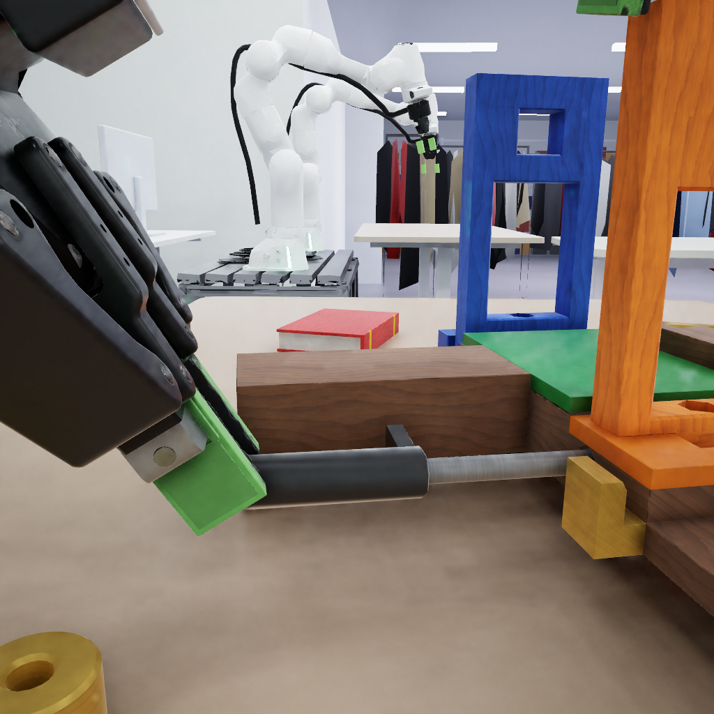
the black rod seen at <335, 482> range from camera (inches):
7.5
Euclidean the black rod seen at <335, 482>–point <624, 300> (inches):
4.0
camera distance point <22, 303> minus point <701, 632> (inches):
-2.7
